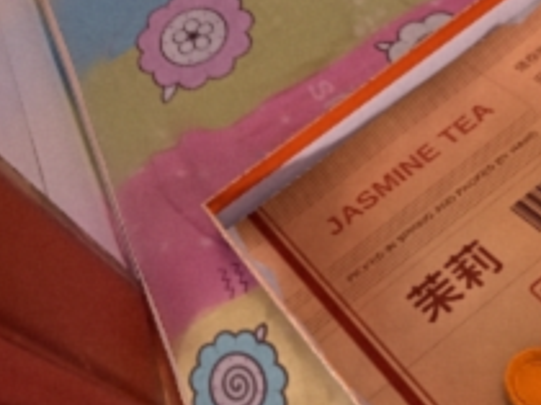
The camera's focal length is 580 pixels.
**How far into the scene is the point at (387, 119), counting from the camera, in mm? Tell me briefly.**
About 364 mm.

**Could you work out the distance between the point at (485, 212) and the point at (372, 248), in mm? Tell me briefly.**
It's about 64 mm.

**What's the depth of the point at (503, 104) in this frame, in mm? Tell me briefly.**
I'd estimate 348 mm.

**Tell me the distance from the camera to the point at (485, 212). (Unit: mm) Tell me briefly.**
Looks like 314 mm.

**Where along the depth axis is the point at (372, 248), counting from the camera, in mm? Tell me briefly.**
Approximately 321 mm.

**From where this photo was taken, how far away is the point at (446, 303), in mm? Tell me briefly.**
The camera is 293 mm from the point at (446, 303).

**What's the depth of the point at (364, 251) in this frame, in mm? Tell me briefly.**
Depth: 321 mm.

